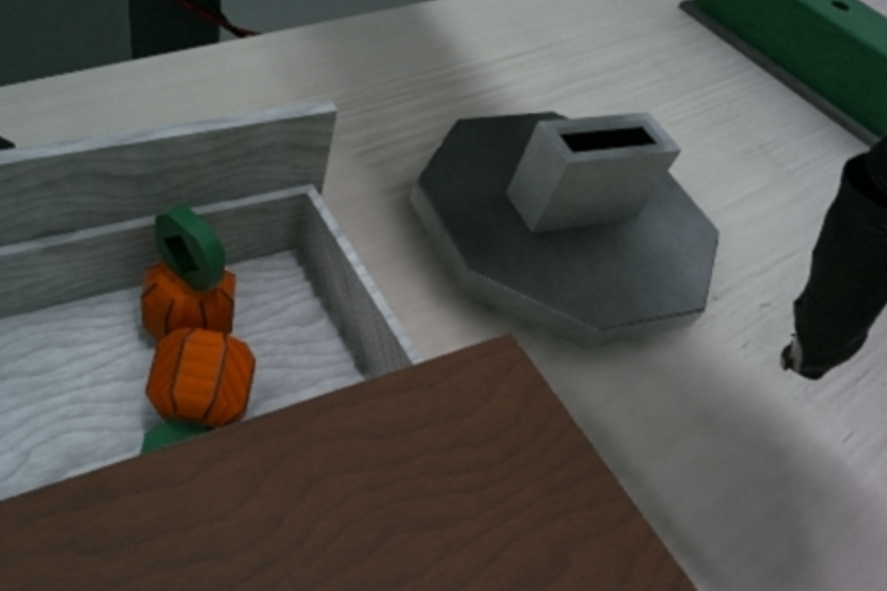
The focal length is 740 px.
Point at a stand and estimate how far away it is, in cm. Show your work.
Location: (507, 221)
Opposite edges: (557, 113), (575, 345)
Size in the image = √((575 − 557)² + (345 − 113)²) = 233 px
True size ≈ 9.7 cm
Distance from the camera = focal length × true size / size in the image = 740 × 9.7 / 233 = 30.8 cm
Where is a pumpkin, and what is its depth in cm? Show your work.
Location: (173, 281)
Opposite edges: (144, 272), (233, 272)
Size in the image = 233 − 144 = 89 px
True size ≈ 2.9 cm
Distance from the camera = focal length × true size / size in the image = 740 × 2.9 / 89 = 24.1 cm
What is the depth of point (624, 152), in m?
0.302
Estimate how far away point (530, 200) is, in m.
0.319
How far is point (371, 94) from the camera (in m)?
0.391
